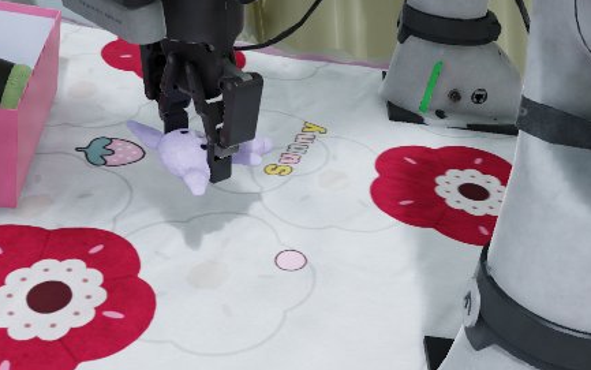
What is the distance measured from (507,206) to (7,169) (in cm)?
48.7

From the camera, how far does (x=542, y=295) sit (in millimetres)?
435

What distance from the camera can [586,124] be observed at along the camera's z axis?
1.372 feet

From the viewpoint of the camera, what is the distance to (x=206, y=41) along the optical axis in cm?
54.2

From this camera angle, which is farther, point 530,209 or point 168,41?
point 168,41

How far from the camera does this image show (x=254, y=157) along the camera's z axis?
0.638m

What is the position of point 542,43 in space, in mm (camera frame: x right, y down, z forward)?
(146, -84, 431)

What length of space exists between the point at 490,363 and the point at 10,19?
2.390ft

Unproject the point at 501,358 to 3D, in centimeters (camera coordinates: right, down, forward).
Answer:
(13.2, 11.1, 46.9)

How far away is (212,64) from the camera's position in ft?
1.813

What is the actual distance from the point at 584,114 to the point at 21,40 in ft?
2.416

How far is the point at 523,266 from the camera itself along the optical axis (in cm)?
44.1

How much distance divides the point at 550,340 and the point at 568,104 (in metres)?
0.141

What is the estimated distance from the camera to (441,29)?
96.3 centimetres

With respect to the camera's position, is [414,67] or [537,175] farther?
[414,67]

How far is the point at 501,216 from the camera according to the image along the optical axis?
464 mm

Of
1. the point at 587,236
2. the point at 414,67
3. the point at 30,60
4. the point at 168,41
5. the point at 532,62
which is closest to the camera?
the point at 587,236
